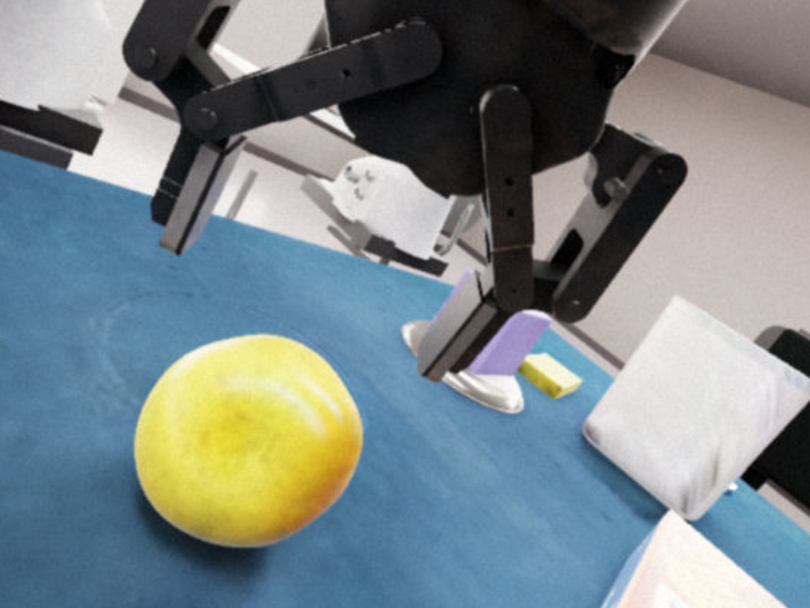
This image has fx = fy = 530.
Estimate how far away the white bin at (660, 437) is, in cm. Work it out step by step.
Real size ≈ 16.5 cm
Edges: (644, 488), (748, 340)
Apparent size = sqrt((748 - 644)^2 + (488 - 340)^2) = 181 px
Distance = focal length * real size / apparent size = 530 * 16.5 / 181 = 48.3 cm
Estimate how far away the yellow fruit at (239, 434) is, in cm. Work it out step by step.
Real size ≈ 6.9 cm
Edges: (171, 366), (320, 514)
Apparent size = sqrt((320 - 171)^2 + (514 - 366)^2) = 210 px
Distance = focal length * real size / apparent size = 530 * 6.9 / 210 = 17.4 cm
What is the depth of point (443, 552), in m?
0.259
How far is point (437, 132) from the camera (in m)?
0.141
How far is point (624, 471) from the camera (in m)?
0.508
